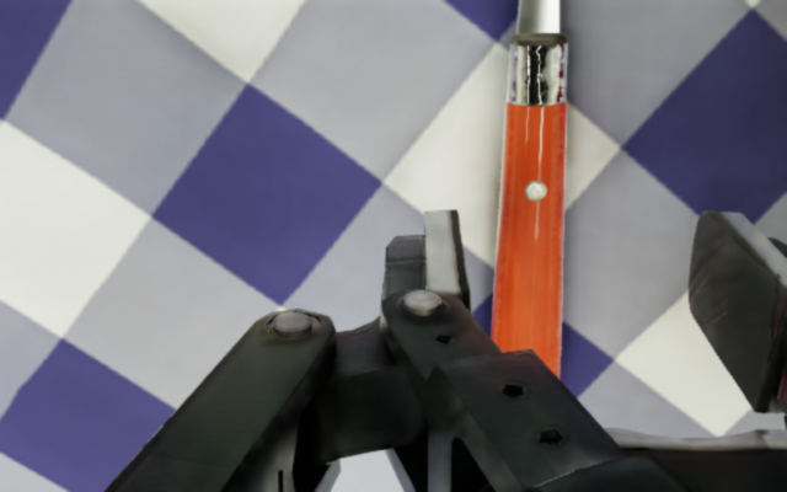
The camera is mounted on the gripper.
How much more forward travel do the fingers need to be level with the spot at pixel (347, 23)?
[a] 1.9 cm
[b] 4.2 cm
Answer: b
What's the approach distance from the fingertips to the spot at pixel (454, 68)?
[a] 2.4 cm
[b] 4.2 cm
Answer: b
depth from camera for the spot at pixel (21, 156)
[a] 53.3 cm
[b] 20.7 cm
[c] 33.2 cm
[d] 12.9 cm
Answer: b
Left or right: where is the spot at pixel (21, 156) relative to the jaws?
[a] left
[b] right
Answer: a
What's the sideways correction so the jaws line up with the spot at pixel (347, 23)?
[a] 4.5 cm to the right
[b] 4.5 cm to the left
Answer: b
